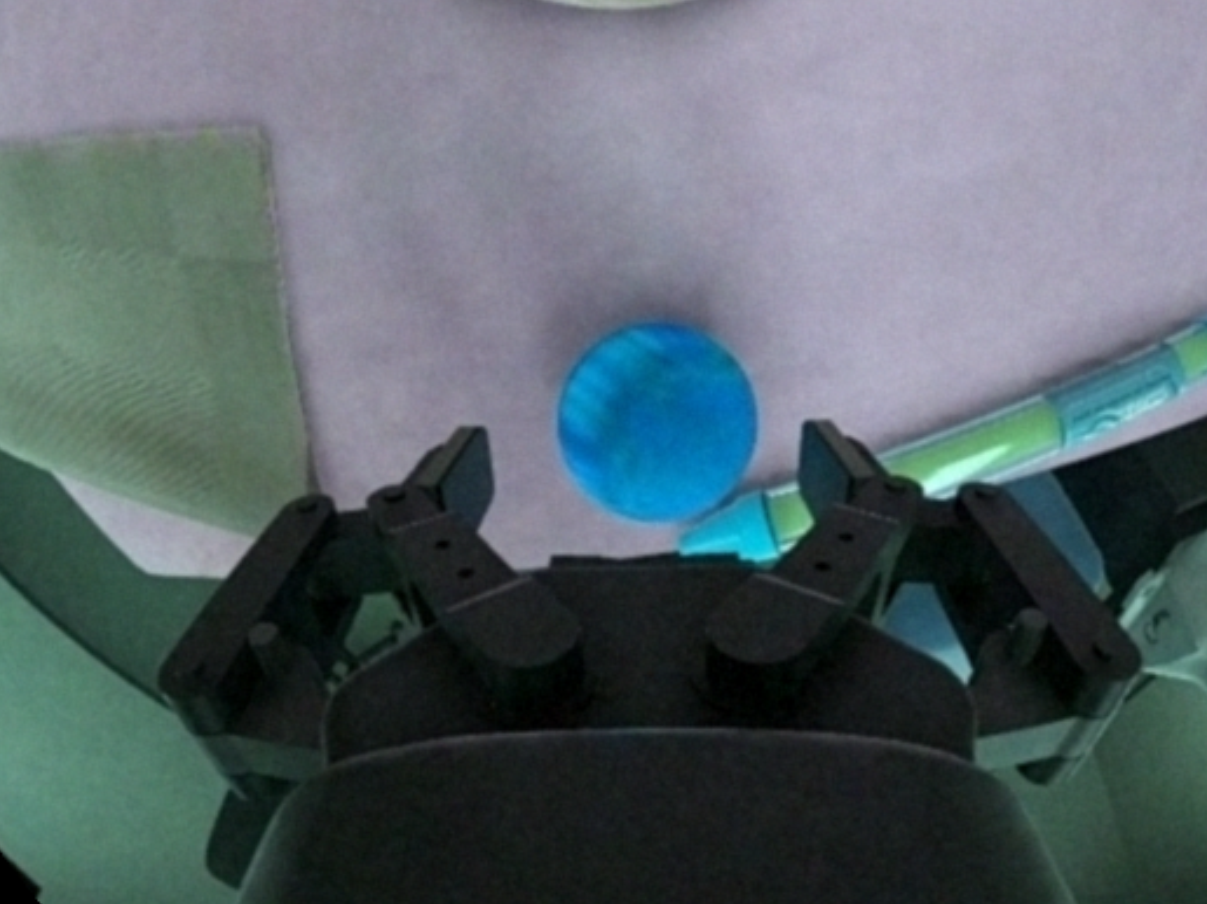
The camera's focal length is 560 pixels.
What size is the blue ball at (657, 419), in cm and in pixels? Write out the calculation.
True size ≈ 5.9 cm
Edge pixels: (657, 323), (657, 522)
Apparent size = 522 - 323 = 199 px
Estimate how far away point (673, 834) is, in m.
0.020
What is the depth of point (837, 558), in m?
0.075
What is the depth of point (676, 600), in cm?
7.6
